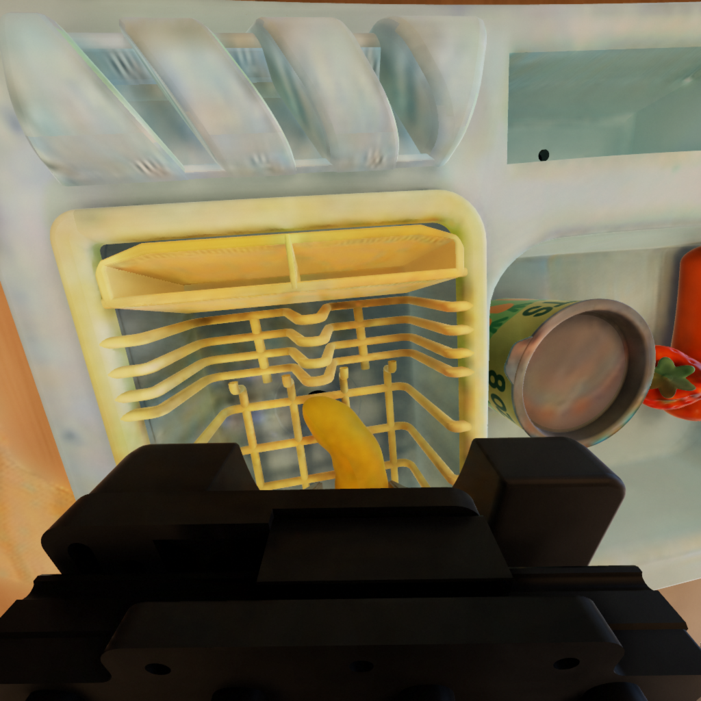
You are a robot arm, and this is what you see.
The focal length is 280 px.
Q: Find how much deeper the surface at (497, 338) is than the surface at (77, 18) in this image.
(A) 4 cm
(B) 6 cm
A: B
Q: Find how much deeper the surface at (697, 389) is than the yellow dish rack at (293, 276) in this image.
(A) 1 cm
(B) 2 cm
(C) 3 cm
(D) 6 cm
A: D
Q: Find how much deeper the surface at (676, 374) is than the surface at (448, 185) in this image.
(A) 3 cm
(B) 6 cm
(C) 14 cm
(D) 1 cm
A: B
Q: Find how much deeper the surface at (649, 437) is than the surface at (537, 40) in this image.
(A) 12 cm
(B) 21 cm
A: A
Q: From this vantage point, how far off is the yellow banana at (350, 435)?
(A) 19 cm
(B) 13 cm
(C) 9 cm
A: B
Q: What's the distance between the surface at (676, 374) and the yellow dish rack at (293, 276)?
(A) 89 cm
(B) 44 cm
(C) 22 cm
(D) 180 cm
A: C
